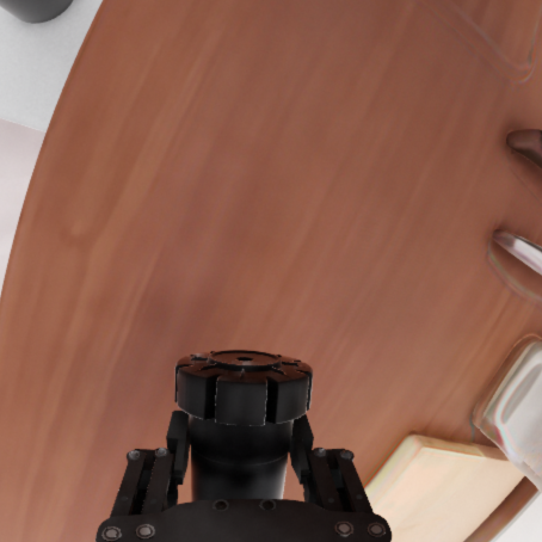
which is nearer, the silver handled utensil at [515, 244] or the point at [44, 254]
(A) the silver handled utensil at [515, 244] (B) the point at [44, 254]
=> B
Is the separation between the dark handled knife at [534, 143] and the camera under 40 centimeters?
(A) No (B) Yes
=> B
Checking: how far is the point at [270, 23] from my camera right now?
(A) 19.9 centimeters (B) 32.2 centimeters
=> A
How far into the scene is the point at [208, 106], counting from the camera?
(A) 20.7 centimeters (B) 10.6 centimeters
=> A
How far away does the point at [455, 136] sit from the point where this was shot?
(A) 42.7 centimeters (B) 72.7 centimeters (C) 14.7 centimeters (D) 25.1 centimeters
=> D
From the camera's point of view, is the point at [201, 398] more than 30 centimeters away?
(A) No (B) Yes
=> A
